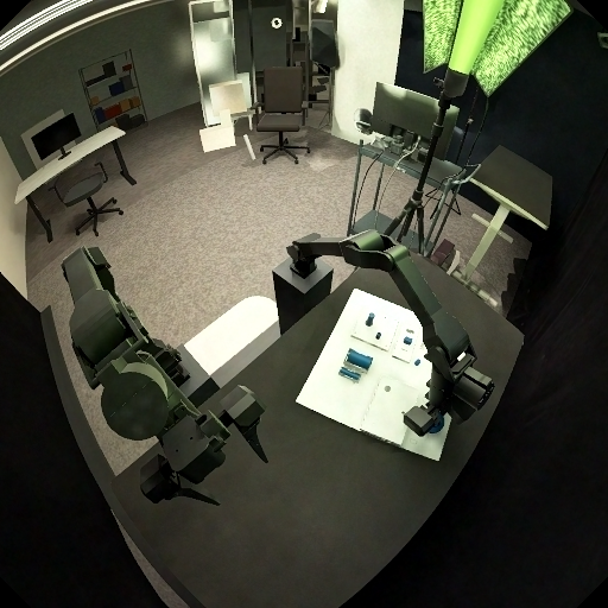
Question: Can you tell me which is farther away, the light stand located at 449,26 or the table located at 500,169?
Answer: The table is more distant.

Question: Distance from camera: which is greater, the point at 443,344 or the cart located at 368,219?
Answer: That would be the cart located at 368,219.

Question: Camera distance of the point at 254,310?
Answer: It's 58.3 inches away.

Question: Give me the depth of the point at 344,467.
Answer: It's about 22.0 inches away.

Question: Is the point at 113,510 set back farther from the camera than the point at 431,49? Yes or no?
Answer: yes

